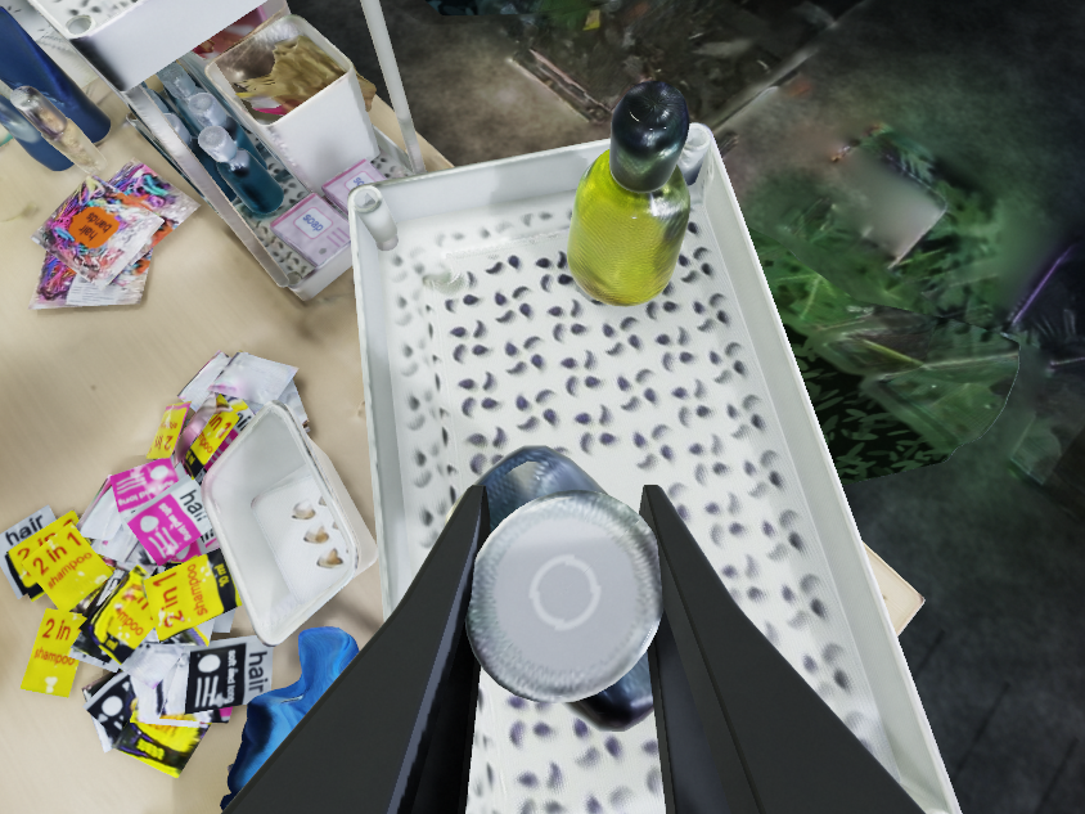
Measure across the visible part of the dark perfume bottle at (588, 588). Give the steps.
Actual span ≈ 3.1 cm
Edge pixels: (473, 582), (661, 593)
Span in the image = √((661 − 473)² + (593 − 582)²) = 188 px
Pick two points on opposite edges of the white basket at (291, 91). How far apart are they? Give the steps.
Actual span ≈ 10.5 cm
Edge pixels: (258, 138), (350, 61)
Span in the image = √((350 − 258)² + (138 − 61)²) = 120 px
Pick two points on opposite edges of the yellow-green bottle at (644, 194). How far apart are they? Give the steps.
Actual span ≈ 4.3 cm
Edge pixels: (578, 183), (690, 202)
Span in the image = √((690 − 578)² + (202 − 183)²) = 114 px
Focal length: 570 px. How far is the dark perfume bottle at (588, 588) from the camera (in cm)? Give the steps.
Distance from the camera = focal length × actual span ÷ span in the image = 570 × 3.1 ÷ 188 = 9.4 cm
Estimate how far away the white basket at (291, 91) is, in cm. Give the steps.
Distance from the camera = focal length × actual span ÷ span in the image = 570 × 10.5 ÷ 120 = 49.9 cm
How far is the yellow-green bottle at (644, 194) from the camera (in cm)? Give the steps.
Distance from the camera = focal length × actual span ÷ span in the image = 570 × 4.3 ÷ 114 = 21.5 cm
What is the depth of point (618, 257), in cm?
22.1
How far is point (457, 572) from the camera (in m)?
0.084
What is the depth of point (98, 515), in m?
0.458
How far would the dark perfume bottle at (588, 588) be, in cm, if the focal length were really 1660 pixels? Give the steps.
Distance from the camera = focal length × actual span ÷ span in the image = 1660 × 3.1 ÷ 188 = 27.4 cm
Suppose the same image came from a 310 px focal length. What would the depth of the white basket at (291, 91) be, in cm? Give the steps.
Distance from the camera = focal length × actual span ÷ span in the image = 310 × 10.5 ÷ 120 = 27.1 cm
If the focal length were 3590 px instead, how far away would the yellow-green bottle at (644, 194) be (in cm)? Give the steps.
Distance from the camera = focal length × actual span ÷ span in the image = 3590 × 4.3 ÷ 114 = 135.4 cm
